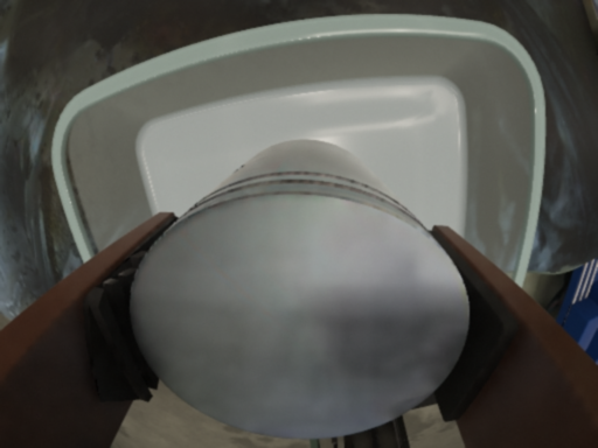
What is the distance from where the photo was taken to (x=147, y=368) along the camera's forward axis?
1.70 inches

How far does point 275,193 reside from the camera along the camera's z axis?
0.030m

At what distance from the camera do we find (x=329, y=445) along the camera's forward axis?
1.427 metres

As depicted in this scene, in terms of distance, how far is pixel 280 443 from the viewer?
4.702ft

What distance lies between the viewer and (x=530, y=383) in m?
0.024

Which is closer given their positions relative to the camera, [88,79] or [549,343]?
[549,343]

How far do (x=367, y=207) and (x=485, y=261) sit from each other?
33mm

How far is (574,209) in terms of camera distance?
0.107 metres

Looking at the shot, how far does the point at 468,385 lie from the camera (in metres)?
0.035

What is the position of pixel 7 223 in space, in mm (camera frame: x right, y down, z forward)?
(-202, 0, 122)

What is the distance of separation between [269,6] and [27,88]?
5.44 inches

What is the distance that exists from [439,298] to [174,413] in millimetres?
1933

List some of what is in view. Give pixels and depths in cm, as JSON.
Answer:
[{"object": "silver piston", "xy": [311, 233], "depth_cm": 3.1}]

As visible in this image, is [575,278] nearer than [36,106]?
No

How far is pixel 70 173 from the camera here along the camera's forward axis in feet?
0.357

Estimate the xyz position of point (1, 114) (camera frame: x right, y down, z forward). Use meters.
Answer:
(-0.183, -0.067, 0.095)

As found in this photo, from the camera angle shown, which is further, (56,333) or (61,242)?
(61,242)

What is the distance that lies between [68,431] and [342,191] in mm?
51
